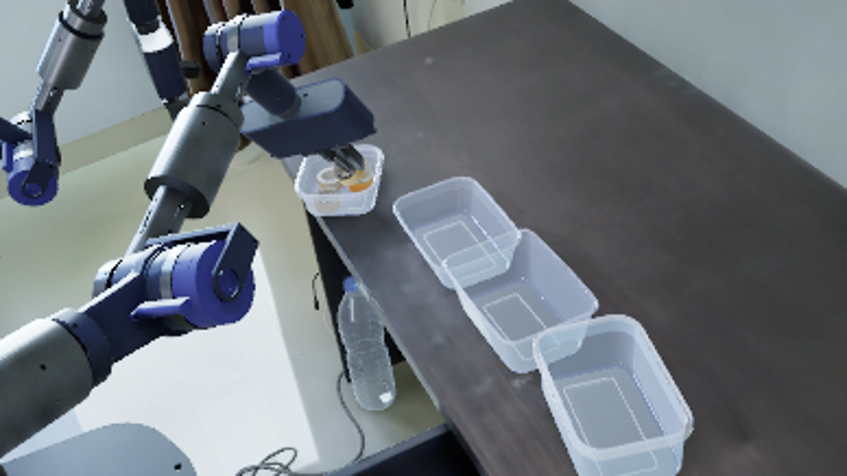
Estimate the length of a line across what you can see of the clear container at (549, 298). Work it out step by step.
True size ≈ 12.7 cm
Opposite edges: (476, 326), (560, 258)
Size in pixels = √((560 − 476)² + (326 − 258)²) = 108 px
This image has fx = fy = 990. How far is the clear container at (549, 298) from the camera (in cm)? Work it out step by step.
Distance = focal length × true size / size in pixels = 990 × 12.7 / 108 = 116.4 cm
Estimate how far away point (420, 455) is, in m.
1.181
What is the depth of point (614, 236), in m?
1.286
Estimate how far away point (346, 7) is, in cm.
300.5
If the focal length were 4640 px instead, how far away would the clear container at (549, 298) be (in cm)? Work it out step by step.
Distance = focal length × true size / size in pixels = 4640 × 12.7 / 108 = 545.6 cm
